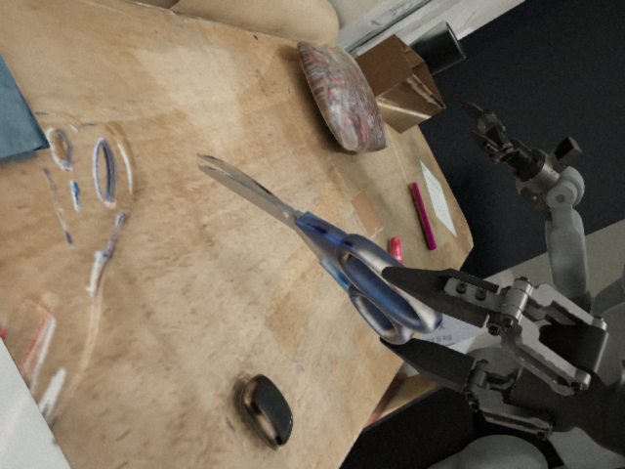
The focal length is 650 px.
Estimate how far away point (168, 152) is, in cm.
54.4
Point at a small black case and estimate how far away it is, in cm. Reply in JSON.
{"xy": [273, 429], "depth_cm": 46.7}
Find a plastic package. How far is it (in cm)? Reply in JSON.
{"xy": [356, 125], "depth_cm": 89.9}
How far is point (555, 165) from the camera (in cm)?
127.2
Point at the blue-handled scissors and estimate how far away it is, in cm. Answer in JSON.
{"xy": [358, 284], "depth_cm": 39.2}
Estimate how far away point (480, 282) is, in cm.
33.4
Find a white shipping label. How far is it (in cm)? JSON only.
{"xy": [445, 219], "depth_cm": 130.4}
